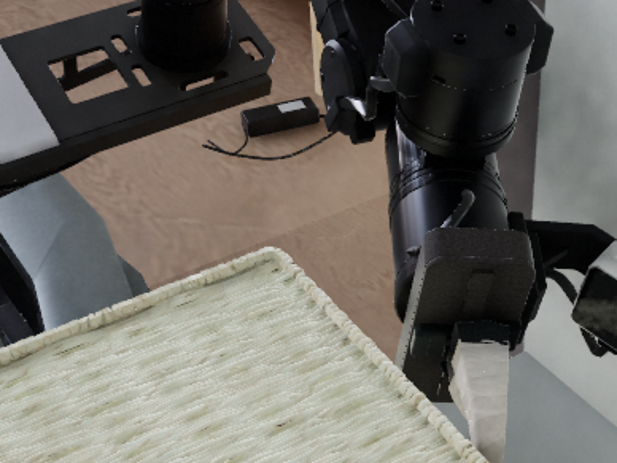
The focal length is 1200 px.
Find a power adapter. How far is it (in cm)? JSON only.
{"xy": [274, 113], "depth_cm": 197.8}
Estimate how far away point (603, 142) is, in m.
0.606
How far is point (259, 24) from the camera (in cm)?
232.4
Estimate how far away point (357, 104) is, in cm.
62.0
